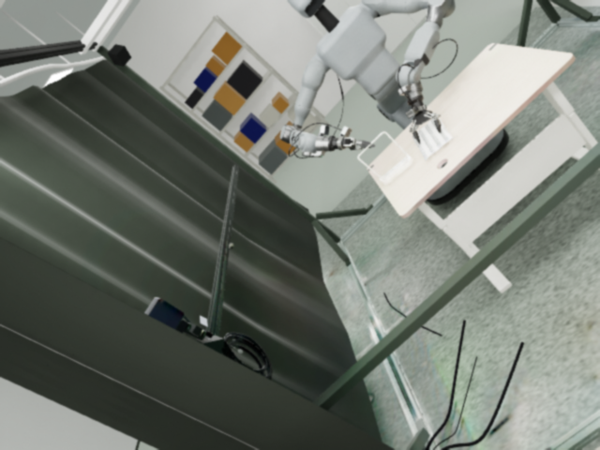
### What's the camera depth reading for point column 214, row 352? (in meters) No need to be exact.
roughly 0.9 m

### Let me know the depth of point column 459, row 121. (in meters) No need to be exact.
roughly 1.8 m

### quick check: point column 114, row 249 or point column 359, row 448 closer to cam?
point column 359, row 448

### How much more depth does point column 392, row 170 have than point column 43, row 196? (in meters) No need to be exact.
roughly 0.5 m

